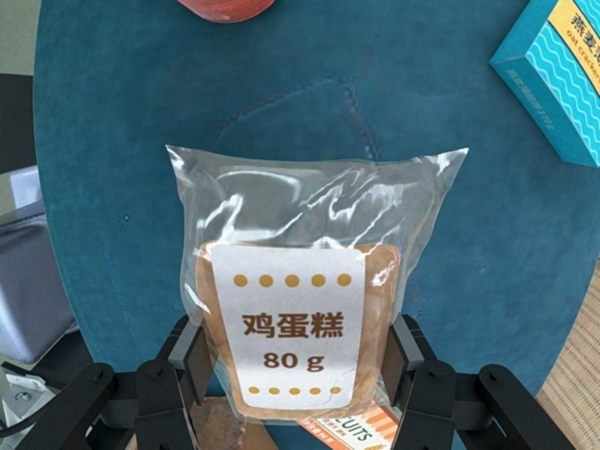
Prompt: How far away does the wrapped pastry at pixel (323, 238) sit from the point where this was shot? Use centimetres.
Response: 8.7 cm.

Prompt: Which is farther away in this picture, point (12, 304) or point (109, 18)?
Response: That's point (12, 304).

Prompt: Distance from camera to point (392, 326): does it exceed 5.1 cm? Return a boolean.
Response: true

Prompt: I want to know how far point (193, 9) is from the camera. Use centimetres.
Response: That's 16.7 cm.

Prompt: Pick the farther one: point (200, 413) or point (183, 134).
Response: Farther: point (200, 413)

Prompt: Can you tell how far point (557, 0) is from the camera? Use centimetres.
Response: Around 13.5 cm.

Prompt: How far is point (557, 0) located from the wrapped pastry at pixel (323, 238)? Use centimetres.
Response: Best guess: 29.0 cm.

